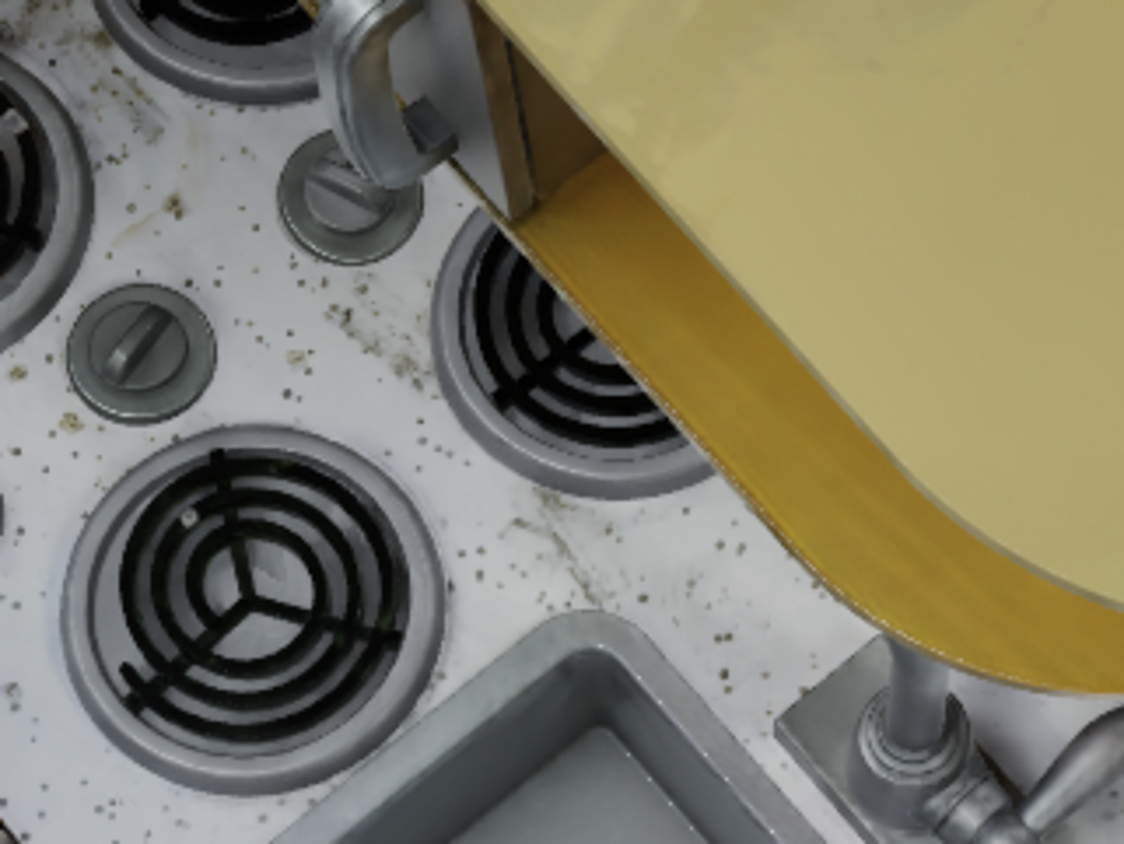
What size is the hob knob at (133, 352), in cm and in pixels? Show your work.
Actual size ~ 3.4 cm
Edges: (105, 381), (171, 315)
Size in the image = sqrt((171 - 105)**2 + (381 - 315)**2) = 93 px
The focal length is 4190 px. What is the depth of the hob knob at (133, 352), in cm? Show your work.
Distance from the camera = focal length * actual size / size in the image = 4190 * 3.4 / 93 = 153.2 cm
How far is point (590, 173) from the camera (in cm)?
127.2
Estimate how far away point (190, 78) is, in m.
1.536
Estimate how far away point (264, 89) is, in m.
1.535
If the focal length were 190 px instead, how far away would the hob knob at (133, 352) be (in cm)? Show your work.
Distance from the camera = focal length * actual size / size in the image = 190 * 3.4 / 93 = 6.9 cm
